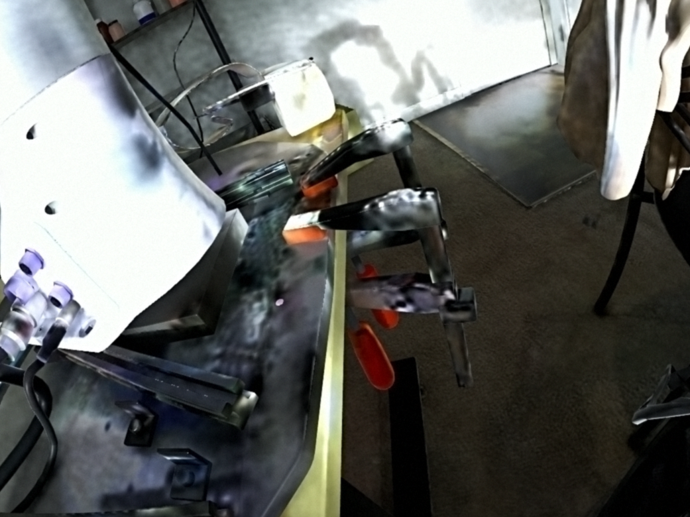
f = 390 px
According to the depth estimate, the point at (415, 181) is 36 centimeters from the camera.
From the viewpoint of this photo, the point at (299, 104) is 47 centimeters away.
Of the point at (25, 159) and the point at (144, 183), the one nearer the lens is the point at (25, 159).
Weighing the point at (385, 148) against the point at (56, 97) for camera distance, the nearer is the point at (56, 97).
